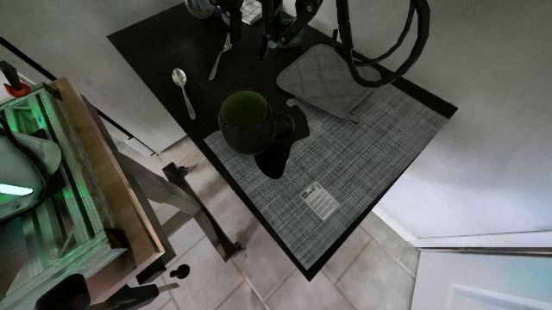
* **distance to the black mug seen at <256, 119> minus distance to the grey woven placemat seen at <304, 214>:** 7 cm.
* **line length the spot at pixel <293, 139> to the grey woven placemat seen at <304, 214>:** 16 cm.
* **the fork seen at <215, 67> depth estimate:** 51 cm.
